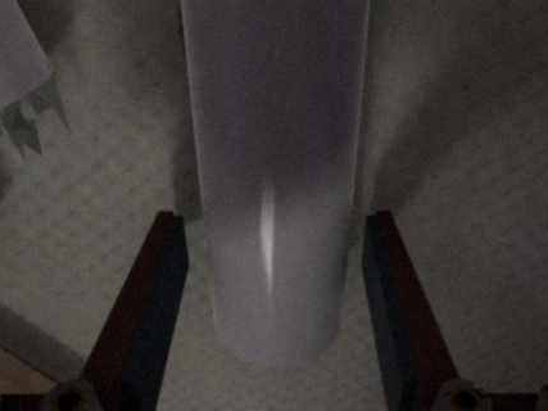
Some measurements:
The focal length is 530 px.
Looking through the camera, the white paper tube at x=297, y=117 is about 109 mm away.
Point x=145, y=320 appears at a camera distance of 121 mm.
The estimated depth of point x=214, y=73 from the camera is 107 mm.
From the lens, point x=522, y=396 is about 101 mm away.
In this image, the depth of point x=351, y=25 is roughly 104 mm.
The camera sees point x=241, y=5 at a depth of 97 mm.
